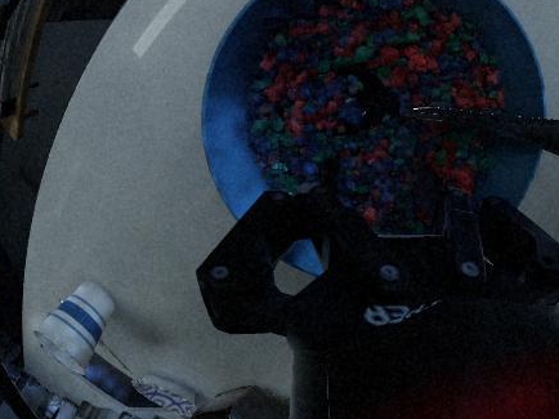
**Question:** What's the distance from the claw tips to the point at [98, 183]? I need it in m. Reply in plain English.
**Answer:** Measured from the fingertips, the point at [98, 183] is 0.255 m away.

**Question:** Determine the vertical component, in the gripper camera image, of the point at [159, 8]'s offset from the gripper's pointing line. I need it in m. Reply in plain English.
**Answer:** Looking through the wrist camera, the vertical separation between the gripper's forward line and the point at [159, 8] is 0.114 m up.

**Question:** What's the distance from the claw tips to the point at [75, 148]? I need it in m. Reply in plain English.
**Answer:** Measured from the fingertips, the point at [75, 148] is 0.276 m away.

**Question:** What is the projected distance from the fingertips to the point at [159, 8] along the approach direction? I need it in m. Reply in plain English.
**Answer:** In the gripper's forward direction, the gap from the tips to the point at [159, 8] measures 0.036 m.

**Question:** I need to line up with the point at [159, 8]. How far sideways? I need it in m. Reply in plain English.
**Answer:** Taken left-right from the claw, the point at [159, 8] is located 0.150 m left.

